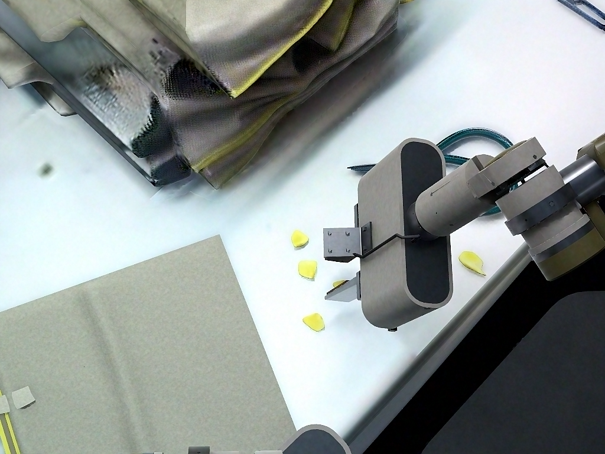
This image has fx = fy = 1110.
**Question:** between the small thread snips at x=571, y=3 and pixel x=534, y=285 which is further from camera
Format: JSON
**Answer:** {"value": "pixel x=534, y=285"}

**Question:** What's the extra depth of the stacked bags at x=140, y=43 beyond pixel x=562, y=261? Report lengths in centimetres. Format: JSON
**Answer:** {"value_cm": 27.6}

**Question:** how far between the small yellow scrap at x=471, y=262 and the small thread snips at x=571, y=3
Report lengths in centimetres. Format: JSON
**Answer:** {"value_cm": 32.9}

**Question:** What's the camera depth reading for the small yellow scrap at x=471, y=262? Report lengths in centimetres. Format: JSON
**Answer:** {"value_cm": 113.2}

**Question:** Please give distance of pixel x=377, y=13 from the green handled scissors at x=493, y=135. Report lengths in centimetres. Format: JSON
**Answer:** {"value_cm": 17.7}

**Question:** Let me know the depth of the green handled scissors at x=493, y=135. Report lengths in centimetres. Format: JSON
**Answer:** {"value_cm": 117.2}

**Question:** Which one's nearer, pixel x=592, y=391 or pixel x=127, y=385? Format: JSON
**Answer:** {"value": "pixel x=127, y=385"}

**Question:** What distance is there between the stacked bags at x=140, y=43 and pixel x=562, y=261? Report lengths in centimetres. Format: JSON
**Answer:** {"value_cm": 48.8}

